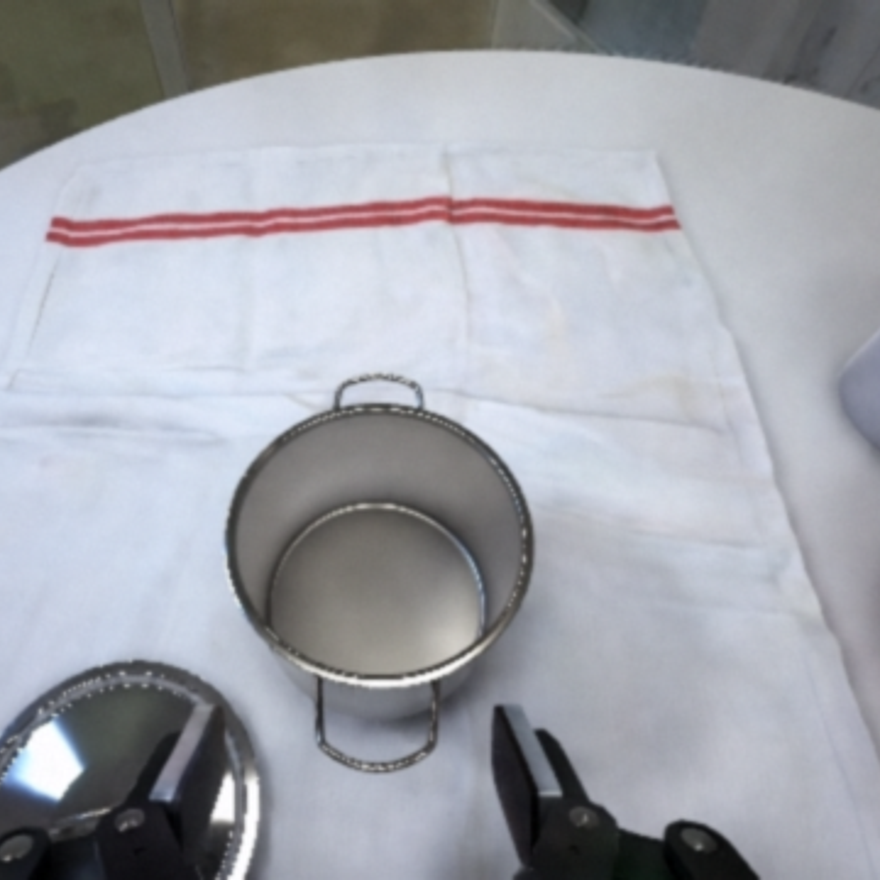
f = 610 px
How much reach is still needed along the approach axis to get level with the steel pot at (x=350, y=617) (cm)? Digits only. 7.3
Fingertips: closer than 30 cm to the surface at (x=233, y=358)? Yes
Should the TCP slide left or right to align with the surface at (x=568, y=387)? right
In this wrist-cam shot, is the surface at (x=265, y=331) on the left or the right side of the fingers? left
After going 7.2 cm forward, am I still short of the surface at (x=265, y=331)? Yes
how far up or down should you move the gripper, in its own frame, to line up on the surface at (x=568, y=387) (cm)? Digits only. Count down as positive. -8.6
